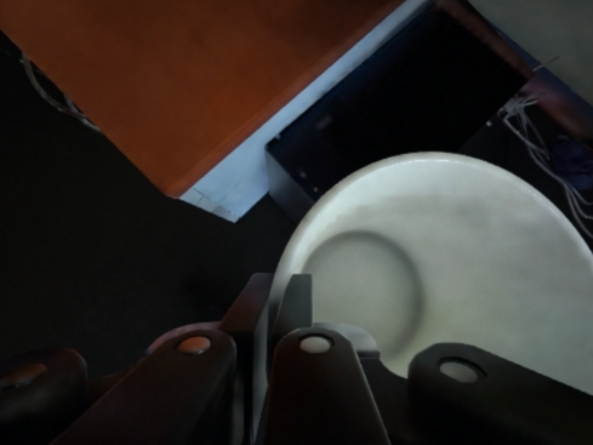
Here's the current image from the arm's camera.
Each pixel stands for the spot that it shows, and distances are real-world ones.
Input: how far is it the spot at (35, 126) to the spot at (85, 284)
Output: 47.1 cm
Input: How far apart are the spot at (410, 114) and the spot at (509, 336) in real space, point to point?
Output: 42.6 cm
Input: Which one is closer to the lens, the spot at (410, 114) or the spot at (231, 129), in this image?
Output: The spot at (231, 129)
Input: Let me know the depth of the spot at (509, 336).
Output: 10.3 cm
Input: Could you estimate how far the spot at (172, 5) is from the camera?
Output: 31.4 cm
